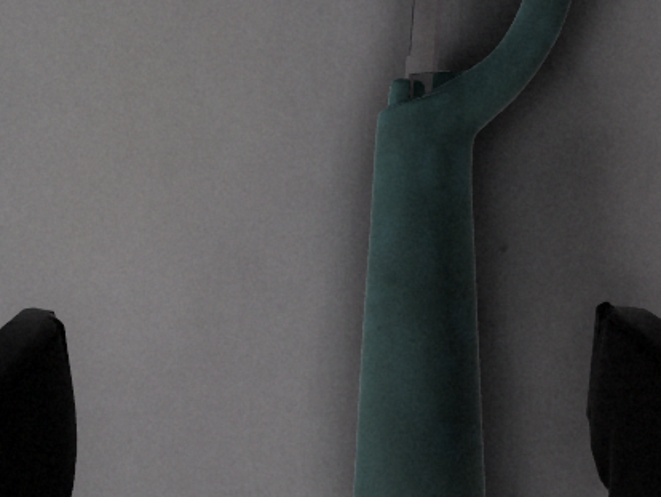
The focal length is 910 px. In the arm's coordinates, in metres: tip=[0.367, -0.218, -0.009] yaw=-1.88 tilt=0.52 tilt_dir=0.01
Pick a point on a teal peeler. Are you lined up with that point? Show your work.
Teal peeler: pixel (417, 339)
Spot straight below the gripper: (371, 344)
Offset right in the image ≈ 0.008 m
Offset up in the image ≈ 0.001 m
Image right, in the arm's axes = (cos(yaw), sin(yaw)) = (cos(-1.88), sin(-1.88)) = (-0.304, -0.953)
Image up, in the arm's axes = (-sin(yaw), cos(yaw)) = (0.953, -0.304)
Move = offset right × image right + offset up × image up = 0.008 × (-0.304, -0.953) + 0.001 × (0.953, -0.304) = (-0.001, -0.008) m
Goal = tip + move = (0.367, -0.218) + (-0.001, -0.008) = (0.366, -0.226) m
Distance to move = √((-0.001)² + (-0.008)²) = 0.008 m
Lined up (within 0.02 m)? 0.008 < 0.02, so yes
